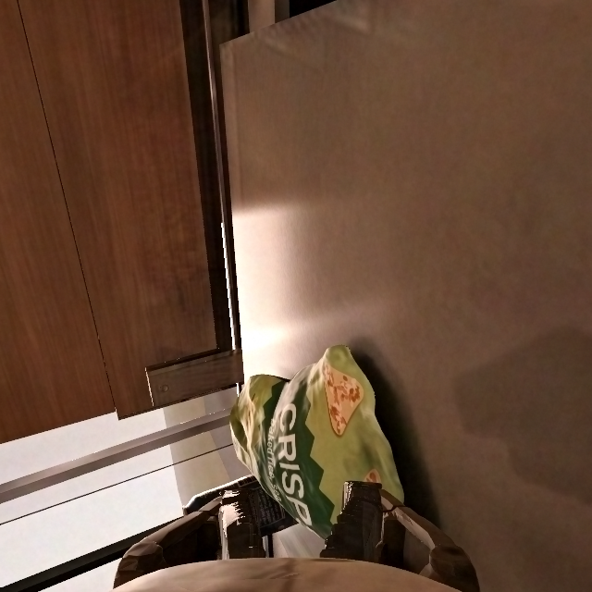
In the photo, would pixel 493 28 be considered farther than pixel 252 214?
No

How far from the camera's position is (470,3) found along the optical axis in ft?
0.530

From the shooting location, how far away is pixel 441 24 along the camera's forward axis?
0.576 ft

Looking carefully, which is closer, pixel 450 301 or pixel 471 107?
pixel 471 107

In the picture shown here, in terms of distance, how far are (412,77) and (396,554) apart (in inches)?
7.62

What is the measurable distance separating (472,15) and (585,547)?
0.682 ft

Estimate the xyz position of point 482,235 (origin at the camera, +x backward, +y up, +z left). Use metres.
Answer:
(-0.178, 0.025, -0.078)

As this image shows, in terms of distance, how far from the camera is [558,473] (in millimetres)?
167

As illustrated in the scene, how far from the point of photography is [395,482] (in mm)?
242

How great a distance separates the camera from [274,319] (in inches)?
17.06

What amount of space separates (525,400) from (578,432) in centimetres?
2.2

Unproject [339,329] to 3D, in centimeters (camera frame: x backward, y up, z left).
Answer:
(-30.9, -2.5, -3.2)

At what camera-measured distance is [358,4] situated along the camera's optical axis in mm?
220

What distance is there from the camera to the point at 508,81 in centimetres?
15.4

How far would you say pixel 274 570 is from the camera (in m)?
0.061

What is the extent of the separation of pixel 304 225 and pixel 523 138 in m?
0.190

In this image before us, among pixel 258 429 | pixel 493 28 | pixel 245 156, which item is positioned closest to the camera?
pixel 493 28

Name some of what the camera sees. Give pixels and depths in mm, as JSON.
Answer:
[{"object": "green chip bag", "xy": [311, 471], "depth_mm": 283}]
